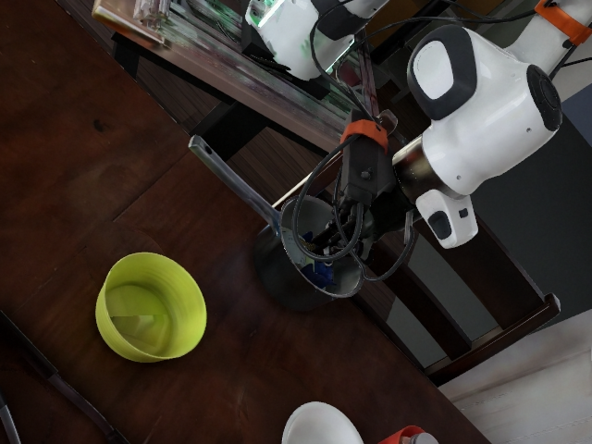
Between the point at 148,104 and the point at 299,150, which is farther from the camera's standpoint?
the point at 299,150

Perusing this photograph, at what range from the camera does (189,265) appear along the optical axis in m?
0.76

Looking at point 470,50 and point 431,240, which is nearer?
point 470,50

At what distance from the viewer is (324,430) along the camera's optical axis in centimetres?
76.2

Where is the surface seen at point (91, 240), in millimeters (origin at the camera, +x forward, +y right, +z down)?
(688, -228, 21)

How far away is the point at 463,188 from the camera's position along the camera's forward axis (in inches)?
26.46

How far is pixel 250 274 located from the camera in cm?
82.7

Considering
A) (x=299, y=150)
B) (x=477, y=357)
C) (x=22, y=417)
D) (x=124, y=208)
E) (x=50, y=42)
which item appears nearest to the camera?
(x=22, y=417)

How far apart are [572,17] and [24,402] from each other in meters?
0.69

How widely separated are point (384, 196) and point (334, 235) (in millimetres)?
104

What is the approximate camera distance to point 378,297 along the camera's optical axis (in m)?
2.31

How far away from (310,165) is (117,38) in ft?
5.05

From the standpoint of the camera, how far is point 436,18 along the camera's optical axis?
2.713ft

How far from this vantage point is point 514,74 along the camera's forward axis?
0.61 metres

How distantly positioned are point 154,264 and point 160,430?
0.575 feet

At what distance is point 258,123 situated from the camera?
108.1cm

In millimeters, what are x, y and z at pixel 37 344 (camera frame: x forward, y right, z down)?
(592, -247, 117)
